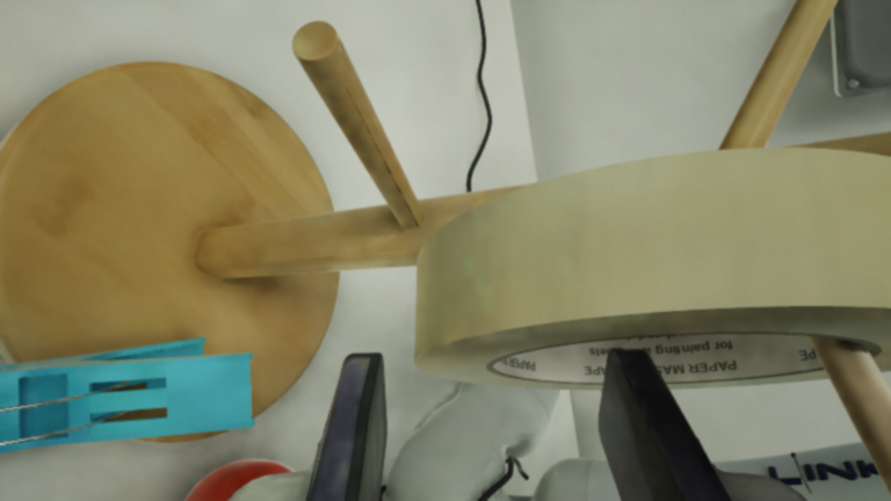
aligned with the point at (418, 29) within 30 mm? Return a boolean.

false

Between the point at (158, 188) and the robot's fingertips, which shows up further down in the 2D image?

the robot's fingertips

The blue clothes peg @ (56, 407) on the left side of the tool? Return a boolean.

true

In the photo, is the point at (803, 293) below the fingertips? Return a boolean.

false

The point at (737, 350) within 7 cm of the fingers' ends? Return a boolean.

false

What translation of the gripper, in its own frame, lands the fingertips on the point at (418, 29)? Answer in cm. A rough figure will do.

left: 3 cm, up: 5 cm, forward: 37 cm

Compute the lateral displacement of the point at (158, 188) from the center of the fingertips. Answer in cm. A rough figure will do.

left: 13 cm

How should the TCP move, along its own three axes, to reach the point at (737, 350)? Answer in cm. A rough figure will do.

right: 7 cm, down: 2 cm, forward: 4 cm

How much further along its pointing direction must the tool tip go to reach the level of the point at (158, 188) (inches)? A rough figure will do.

5 in

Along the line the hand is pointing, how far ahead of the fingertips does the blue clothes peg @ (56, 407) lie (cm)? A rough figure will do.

4 cm

